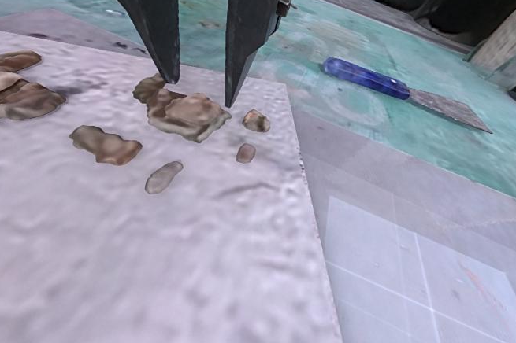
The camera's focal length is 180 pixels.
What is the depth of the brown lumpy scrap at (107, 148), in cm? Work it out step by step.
True size ≈ 3.2 cm
Endpoints: (69, 135), (133, 157)
Size in pixels = √((133 − 69)² + (157 − 135)²) = 68 px
Distance = focal length × true size ÷ size in pixels = 180 × 3.2 ÷ 68 = 8.5 cm
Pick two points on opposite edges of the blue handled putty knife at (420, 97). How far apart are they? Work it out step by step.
True size ≈ 21.9 cm
Endpoints: (323, 62), (481, 119)
Size in pixels = √((481 − 323)² + (119 − 62)²) = 168 px
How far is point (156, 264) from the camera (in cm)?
6.3
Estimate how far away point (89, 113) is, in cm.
9.5
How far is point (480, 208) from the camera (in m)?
0.13
